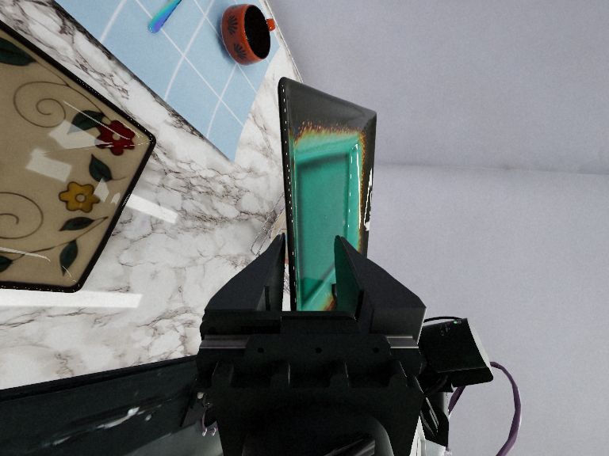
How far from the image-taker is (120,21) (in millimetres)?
290

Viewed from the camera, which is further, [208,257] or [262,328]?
[208,257]

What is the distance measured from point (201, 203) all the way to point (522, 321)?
85.1 centimetres

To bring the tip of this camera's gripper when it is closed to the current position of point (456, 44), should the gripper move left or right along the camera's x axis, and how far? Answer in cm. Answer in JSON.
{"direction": "right", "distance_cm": 30.4}

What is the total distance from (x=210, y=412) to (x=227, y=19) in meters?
0.793

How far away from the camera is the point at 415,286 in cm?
76.9

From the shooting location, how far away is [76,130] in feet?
0.871

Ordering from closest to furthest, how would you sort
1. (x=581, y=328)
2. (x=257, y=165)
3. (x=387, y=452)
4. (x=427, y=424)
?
(x=387, y=452) < (x=427, y=424) < (x=257, y=165) < (x=581, y=328)

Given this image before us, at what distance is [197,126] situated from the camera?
0.397 meters

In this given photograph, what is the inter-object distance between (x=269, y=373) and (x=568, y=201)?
99.3 cm

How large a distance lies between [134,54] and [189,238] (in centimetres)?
26.8

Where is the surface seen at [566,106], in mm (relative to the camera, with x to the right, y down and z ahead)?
(586, -272, 545)

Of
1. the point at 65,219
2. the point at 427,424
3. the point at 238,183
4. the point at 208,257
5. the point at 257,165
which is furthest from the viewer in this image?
the point at 257,165

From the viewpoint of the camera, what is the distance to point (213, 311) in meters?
0.096

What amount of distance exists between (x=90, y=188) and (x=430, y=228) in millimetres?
855

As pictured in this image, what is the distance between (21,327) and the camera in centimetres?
25.9

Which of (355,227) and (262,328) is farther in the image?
(355,227)

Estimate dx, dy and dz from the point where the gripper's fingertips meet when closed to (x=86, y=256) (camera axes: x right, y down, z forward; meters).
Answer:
(-0.258, 0.014, 0.107)

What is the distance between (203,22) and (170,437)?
2.394 feet

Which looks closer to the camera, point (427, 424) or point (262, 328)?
point (262, 328)

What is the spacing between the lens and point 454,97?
0.605m

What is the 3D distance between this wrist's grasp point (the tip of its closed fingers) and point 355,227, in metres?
0.146

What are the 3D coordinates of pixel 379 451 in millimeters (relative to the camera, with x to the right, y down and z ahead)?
(24, 71, 78)

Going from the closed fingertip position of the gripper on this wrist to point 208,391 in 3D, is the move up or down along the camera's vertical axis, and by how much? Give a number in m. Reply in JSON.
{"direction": "down", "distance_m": 0.036}

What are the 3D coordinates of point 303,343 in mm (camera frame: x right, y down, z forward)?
(0, 39, 83)

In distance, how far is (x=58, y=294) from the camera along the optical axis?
0.925ft

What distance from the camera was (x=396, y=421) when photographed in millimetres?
89
